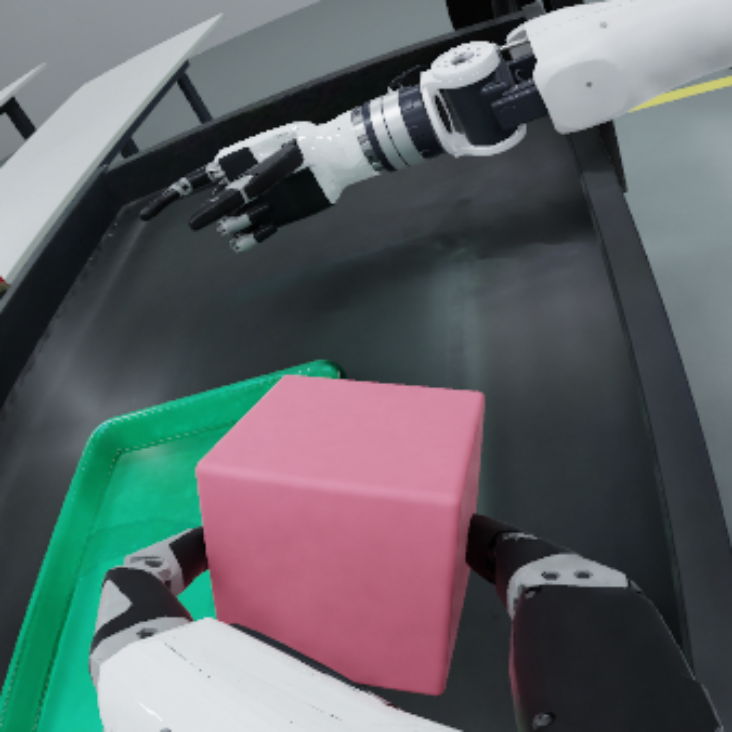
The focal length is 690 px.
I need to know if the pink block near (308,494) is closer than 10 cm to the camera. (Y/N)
N.
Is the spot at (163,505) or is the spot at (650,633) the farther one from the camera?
The spot at (163,505).
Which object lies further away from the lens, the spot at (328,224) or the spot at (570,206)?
The spot at (328,224).
